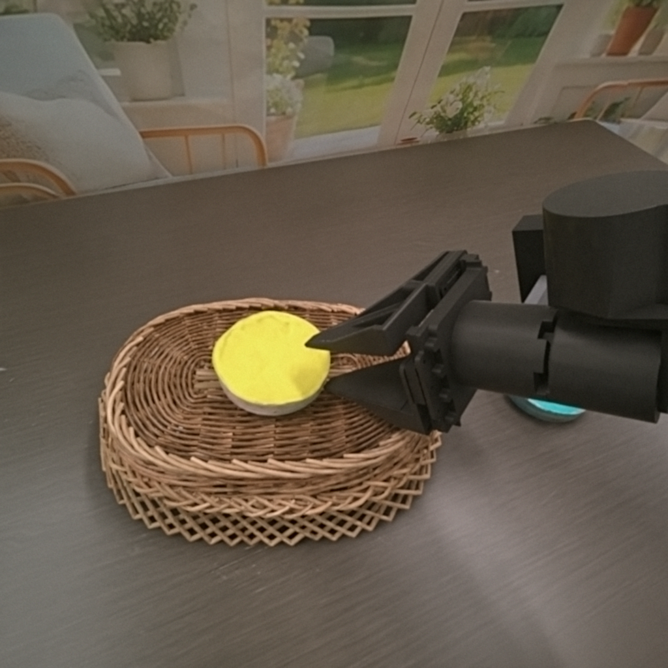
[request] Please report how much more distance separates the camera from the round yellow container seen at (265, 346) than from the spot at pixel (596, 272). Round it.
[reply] 6 inches
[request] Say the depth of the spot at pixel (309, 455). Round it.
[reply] 13 inches
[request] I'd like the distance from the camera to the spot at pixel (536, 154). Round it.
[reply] 32 inches
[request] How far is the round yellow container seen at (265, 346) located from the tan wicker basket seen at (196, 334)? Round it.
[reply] 3 inches
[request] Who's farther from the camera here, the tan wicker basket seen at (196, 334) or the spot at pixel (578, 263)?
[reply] the tan wicker basket seen at (196, 334)
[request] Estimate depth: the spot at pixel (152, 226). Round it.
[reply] 23 inches
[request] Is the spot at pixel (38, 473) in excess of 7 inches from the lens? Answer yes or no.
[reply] yes
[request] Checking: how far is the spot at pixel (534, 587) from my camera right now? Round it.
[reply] 13 inches
